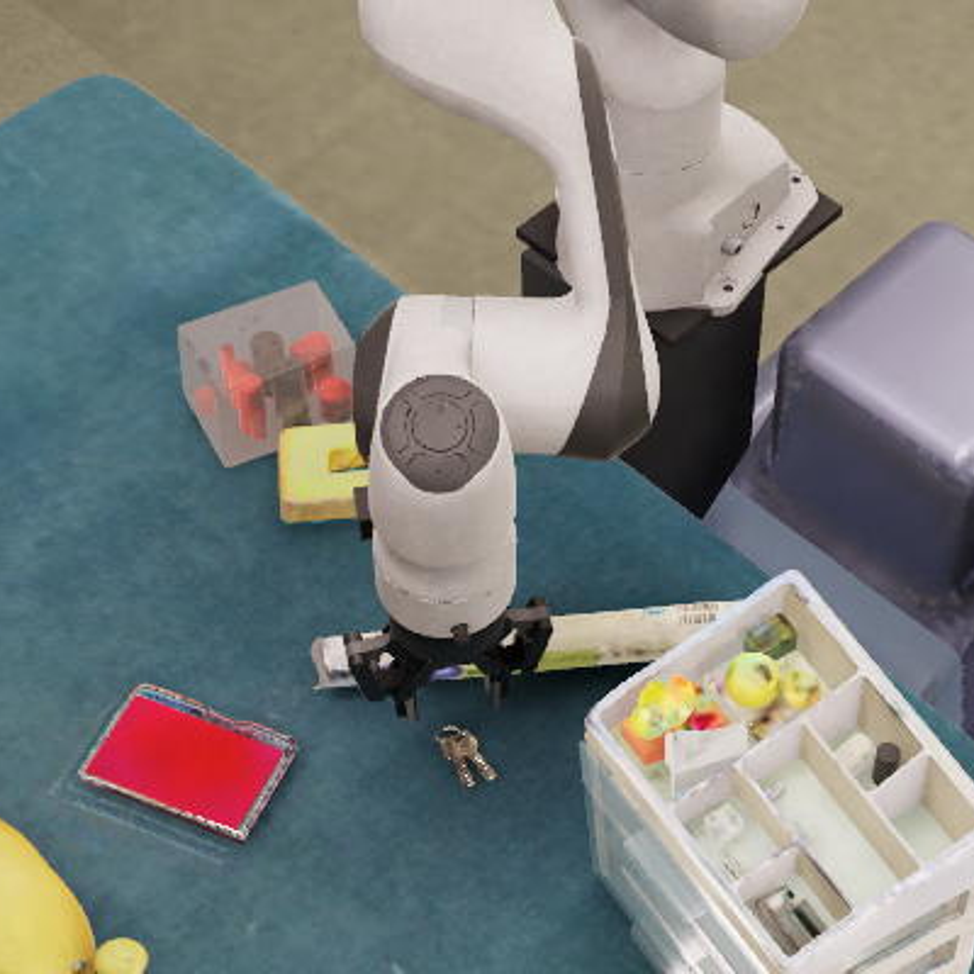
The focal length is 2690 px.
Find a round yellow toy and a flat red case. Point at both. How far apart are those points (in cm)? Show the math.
Round yellow toy: pixel (746, 683), depth ≈ 161.6 cm
Flat red case: pixel (142, 746), depth ≈ 183.6 cm
Gap in the image plane ≈ 41.0 cm
Depth gap = 183.6 - 161.6 = 22.0 cm
Straight-line distance = √(gap in the image plane² + depth gap²) = √(41.0² + 22.0²) = 46.5 cm
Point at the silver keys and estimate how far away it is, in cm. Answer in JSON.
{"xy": [471, 743], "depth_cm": 185.5}
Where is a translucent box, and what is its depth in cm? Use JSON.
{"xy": [281, 349], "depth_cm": 197.1}
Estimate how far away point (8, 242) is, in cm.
213.2
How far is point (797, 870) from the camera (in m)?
1.588
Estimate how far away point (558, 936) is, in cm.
177.1
